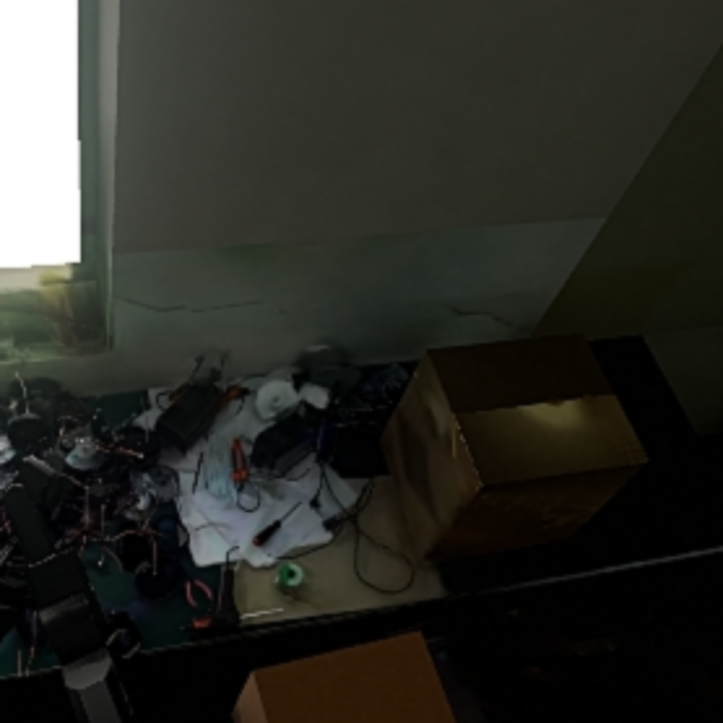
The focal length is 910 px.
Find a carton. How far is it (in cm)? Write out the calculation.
Location: (544, 414)
Edges: (388, 463), (628, 422)
Size in pixels = √((628 − 388)² + (463 − 422)²) = 243 px
Real size ≈ 57.2 cm
Depth = focal length × real size / size in pixels = 910 × 57.2 / 243 = 214.2 cm
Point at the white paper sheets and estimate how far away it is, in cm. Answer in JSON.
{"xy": [279, 490], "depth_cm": 225.9}
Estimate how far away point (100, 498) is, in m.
2.150
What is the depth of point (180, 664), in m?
2.758
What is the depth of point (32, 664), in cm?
194.9
